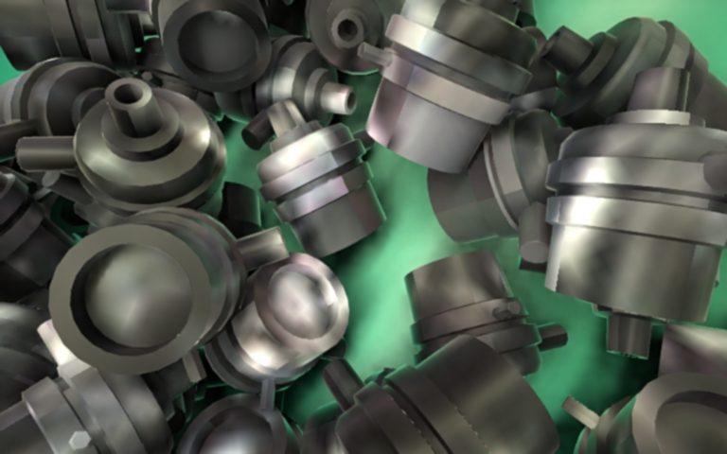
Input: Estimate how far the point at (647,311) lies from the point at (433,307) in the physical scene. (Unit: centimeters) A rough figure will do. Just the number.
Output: 5
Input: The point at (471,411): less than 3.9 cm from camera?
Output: nope
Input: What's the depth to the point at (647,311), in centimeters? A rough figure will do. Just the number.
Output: 7
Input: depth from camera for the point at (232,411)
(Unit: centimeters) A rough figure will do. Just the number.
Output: 11
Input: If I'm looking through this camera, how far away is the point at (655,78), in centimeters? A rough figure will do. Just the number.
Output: 8
